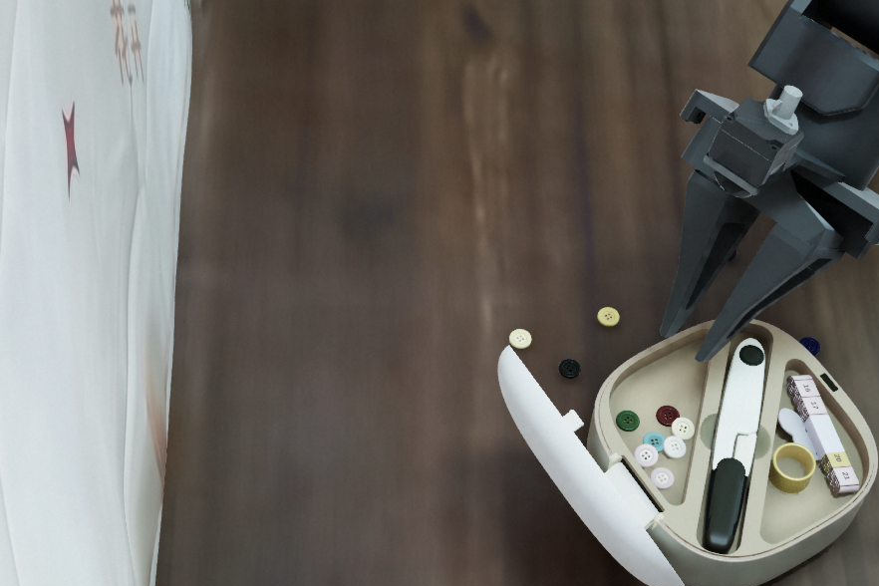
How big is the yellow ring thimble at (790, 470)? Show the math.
Physical size ≈ 2.3 cm
Edge pixels: (781, 490), (802, 445)
Size in pixels = √((802 − 781)² + (490 − 445)²) = 50 px
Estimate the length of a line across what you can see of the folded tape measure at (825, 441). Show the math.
Physical size ≈ 6.3 cm
Edge pixels: (797, 375), (848, 492)
Size in pixels = √((848 − 797)² + (492 − 375)²) = 128 px
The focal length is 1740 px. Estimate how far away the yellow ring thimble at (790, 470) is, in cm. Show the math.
Distance = focal length × physical size / size in pixels = 1740 × 2.3 / 50 = 80.0 cm
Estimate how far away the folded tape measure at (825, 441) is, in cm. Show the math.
Distance = focal length × physical size / size in pixels = 1740 × 6.3 / 128 = 85.6 cm
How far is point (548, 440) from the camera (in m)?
0.689
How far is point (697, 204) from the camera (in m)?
0.745
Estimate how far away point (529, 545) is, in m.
0.809
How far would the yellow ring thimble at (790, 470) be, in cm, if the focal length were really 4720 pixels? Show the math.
Distance = focal length × physical size / size in pixels = 4720 × 2.3 / 50 = 217.1 cm
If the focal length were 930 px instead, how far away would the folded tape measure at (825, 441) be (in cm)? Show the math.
Distance = focal length × physical size / size in pixels = 930 × 6.3 / 128 = 45.8 cm
